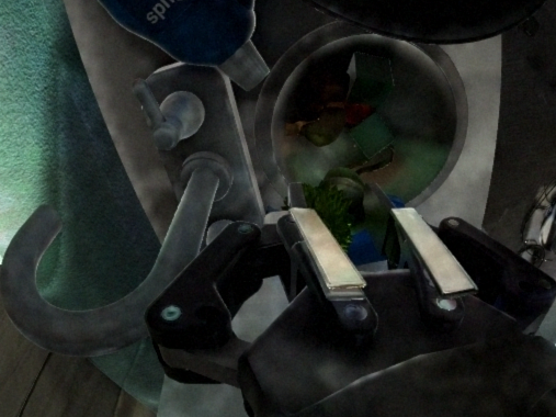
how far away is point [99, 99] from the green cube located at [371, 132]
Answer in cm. 21.6 cm
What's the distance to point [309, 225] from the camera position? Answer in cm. 11.1 cm
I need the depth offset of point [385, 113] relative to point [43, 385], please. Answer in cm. -17.0 cm
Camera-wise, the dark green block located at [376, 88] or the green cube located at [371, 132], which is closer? the dark green block
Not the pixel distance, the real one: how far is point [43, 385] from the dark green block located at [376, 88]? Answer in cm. 70.6 cm
